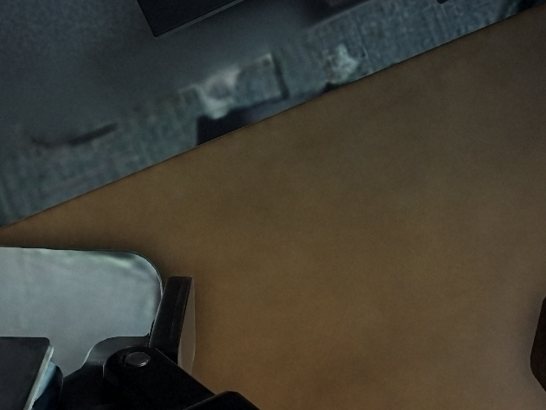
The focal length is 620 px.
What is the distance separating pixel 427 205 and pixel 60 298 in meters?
0.104

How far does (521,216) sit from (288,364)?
3.05 inches

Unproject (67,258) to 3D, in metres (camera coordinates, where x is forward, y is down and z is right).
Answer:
(0.166, 0.014, -0.056)

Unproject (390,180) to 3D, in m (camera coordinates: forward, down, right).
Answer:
(0.174, -0.007, 0.032)

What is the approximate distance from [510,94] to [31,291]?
141mm

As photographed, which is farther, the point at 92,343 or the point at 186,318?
the point at 92,343

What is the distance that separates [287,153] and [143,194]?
0.041 m

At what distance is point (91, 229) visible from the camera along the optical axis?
0.170m

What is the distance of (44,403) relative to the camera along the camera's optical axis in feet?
0.325

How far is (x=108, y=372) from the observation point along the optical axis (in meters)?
0.109

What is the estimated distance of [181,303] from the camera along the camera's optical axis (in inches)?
5.45

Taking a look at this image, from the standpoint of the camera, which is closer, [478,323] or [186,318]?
[186,318]

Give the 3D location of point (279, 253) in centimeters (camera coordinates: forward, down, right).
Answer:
(17.3, 1.4, 0.2)

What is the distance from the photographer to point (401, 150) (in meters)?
0.173

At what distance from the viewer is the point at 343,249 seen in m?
0.174

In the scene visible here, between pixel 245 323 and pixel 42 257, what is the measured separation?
58mm

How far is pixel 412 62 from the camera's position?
17.1 centimetres

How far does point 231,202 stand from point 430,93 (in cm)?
6.2

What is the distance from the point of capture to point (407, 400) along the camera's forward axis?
17.9 centimetres

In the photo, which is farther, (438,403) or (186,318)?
(438,403)

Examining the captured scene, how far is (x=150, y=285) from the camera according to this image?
168 mm
